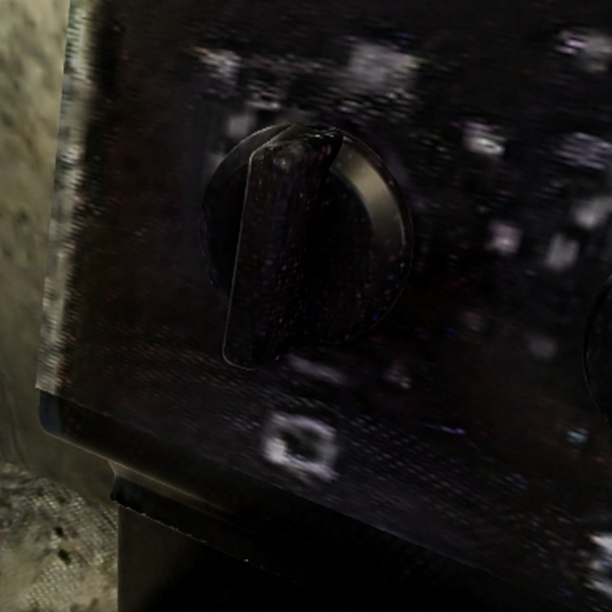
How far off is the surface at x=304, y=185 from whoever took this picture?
5.1 inches

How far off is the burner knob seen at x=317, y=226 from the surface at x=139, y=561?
7.2 inches

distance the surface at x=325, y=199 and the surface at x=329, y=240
0.3 inches

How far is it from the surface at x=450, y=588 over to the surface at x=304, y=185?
3.8 inches

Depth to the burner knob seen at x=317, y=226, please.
5.5 inches

